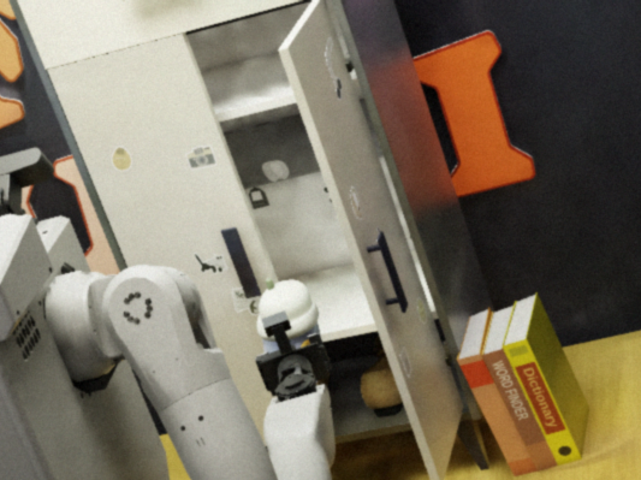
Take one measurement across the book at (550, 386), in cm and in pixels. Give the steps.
Actual span ≈ 29.3 cm
Endpoints: (513, 306), (582, 455)
Span in pixels = sqrt((582 - 513)^2 + (455 - 306)^2) = 164 px
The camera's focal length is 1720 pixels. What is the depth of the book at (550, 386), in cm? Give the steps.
Depth = focal length * actual span / span in pixels = 1720 * 29.3 / 164 = 307.3 cm
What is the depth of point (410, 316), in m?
2.906
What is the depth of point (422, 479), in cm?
319.7
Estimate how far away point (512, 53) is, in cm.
329.2
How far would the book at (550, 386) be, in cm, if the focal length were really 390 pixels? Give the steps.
Depth = focal length * actual span / span in pixels = 390 * 29.3 / 164 = 69.7 cm
